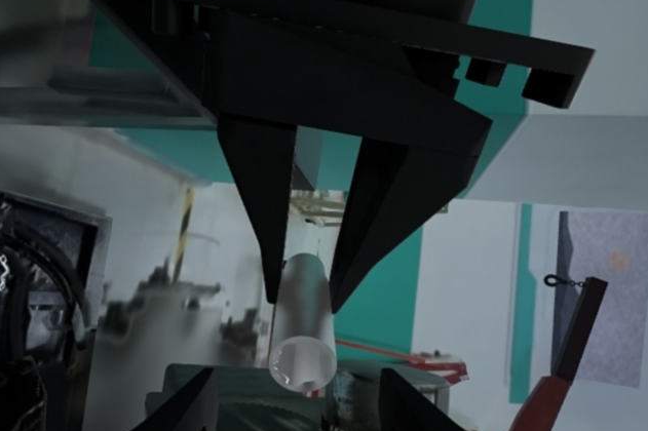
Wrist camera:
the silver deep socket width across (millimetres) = 19
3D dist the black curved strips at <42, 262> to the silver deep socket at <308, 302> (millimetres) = 854
